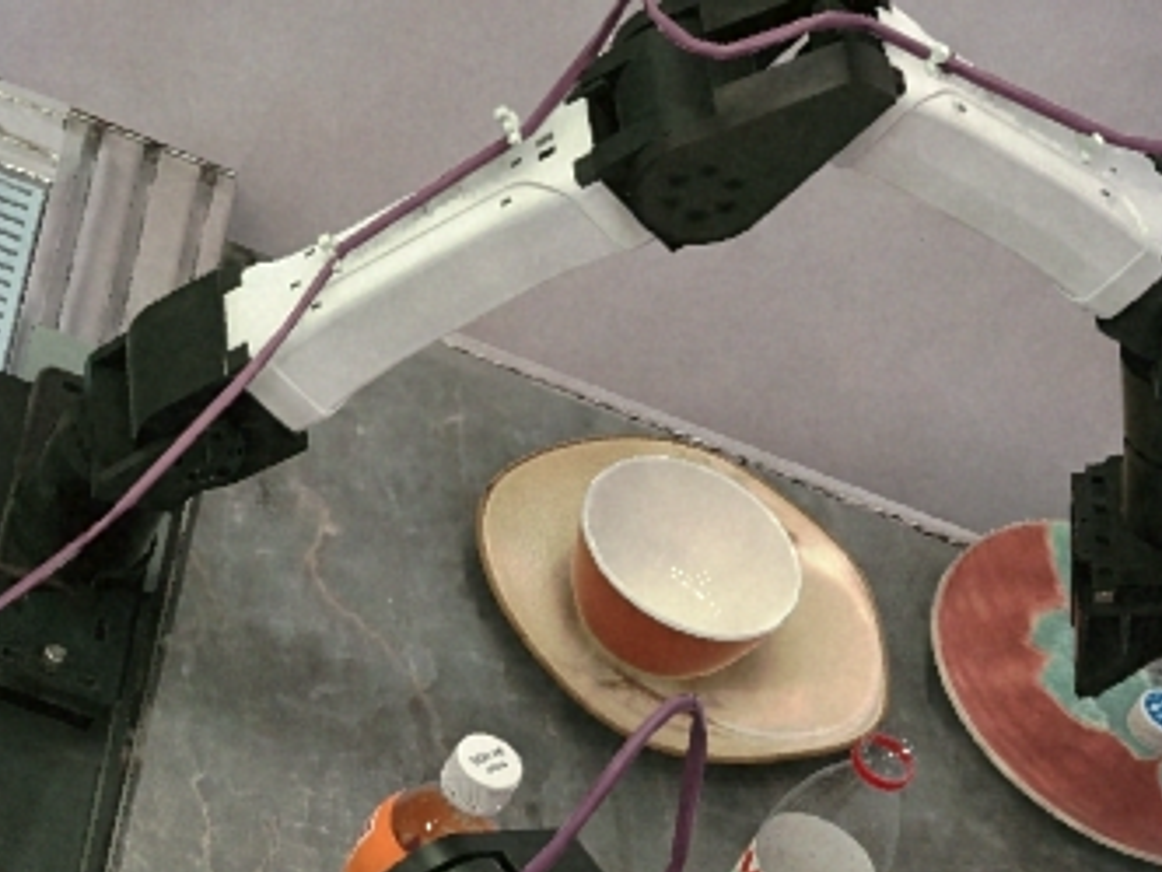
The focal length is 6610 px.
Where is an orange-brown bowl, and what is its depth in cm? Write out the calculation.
Pixel: (652, 565)
Edge pixels: (591, 483), (755, 647)
Apparent size = sqrt((755 - 591)^2 + (647 - 483)^2) = 232 px
True size: about 11.1 cm
Distance = focal length * true size / apparent size = 6610 * 11.1 / 232 = 316.3 cm
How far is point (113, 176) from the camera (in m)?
3.238
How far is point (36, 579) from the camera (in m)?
2.851
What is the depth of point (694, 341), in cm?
331.5
